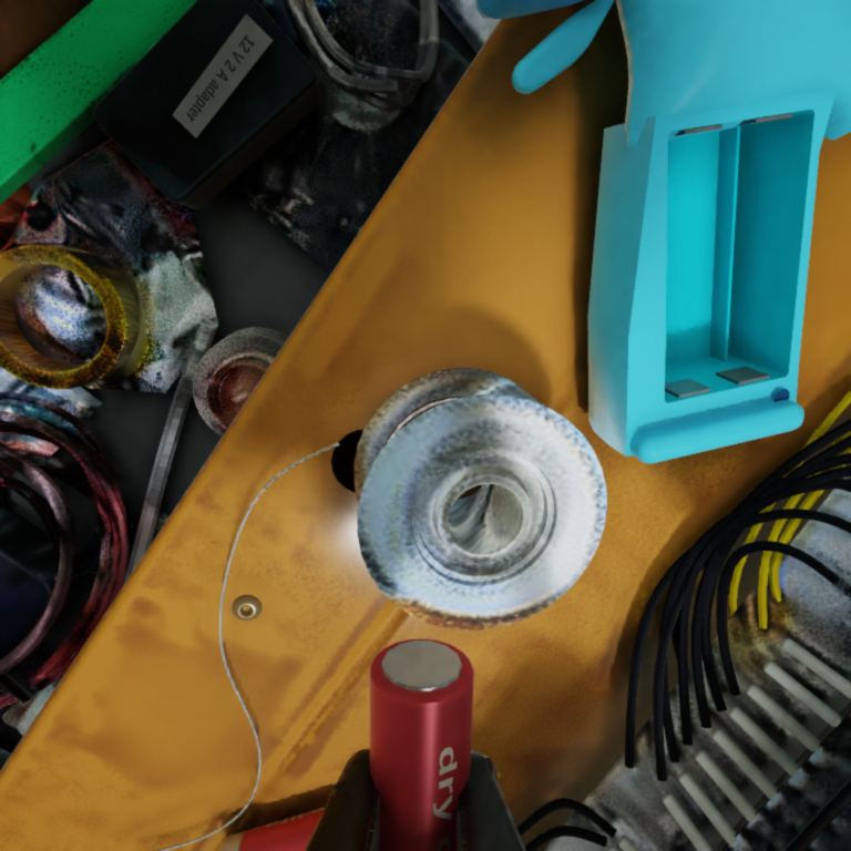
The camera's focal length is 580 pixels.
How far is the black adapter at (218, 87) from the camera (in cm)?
19.9
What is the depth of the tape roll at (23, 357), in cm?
22.3
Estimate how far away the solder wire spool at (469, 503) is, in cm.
14.0
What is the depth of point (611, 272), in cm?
12.6
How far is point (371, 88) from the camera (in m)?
0.212
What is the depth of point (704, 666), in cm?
16.5
